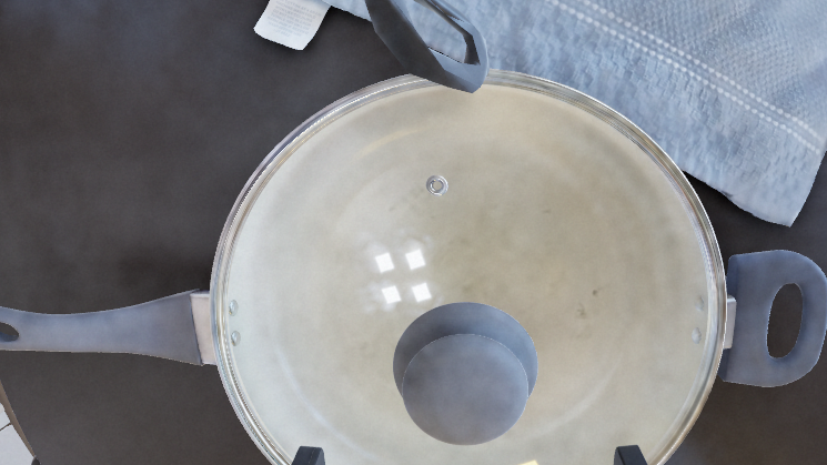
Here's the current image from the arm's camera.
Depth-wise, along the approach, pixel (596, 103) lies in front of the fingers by 9.7 centimetres.
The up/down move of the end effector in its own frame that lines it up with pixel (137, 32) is 16.7 centimetres up.
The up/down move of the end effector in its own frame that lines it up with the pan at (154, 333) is 1.3 centimetres down.
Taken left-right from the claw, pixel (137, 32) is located 22.1 centimetres left.
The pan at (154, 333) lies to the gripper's left.
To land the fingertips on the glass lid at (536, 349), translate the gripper 3.2 centimetres right, 0.1 centimetres up and 8.1 centimetres forward.
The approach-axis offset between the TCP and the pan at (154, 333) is 11.0 centimetres.
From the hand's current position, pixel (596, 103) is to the right.
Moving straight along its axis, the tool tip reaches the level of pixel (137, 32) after 17.5 centimetres.
